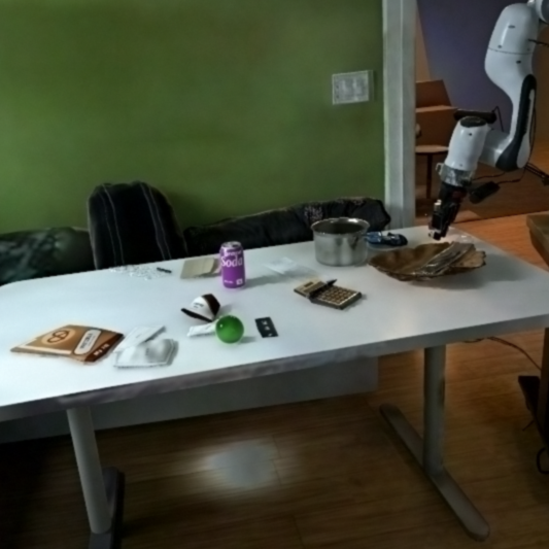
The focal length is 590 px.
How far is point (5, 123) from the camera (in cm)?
230.5
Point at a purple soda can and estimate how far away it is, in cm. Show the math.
Location: (233, 265)
Opposite edges: (230, 242), (235, 289)
Span in the image = sqrt((235 - 230)^2 + (289 - 242)^2) = 47 px
Physical span: about 13.2 cm
Distance = focal length * physical span / span in the image = 590 * 13.2 / 47 = 165.7 cm
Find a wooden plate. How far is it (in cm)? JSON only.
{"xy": [407, 265], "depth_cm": 165.4}
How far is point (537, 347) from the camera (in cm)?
264.9
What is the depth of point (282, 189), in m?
2.534
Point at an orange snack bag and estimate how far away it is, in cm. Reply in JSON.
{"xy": [81, 348], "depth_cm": 134.3}
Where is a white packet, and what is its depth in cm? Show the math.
Location: (128, 357)
Opposite edges: (114, 356), (173, 350)
Span in the image = sqrt((173 - 114)^2 + (356 - 350)^2) = 59 px
Physical span: about 13.1 cm
Distance = focal length * physical span / span in the image = 590 * 13.1 / 59 = 131.0 cm
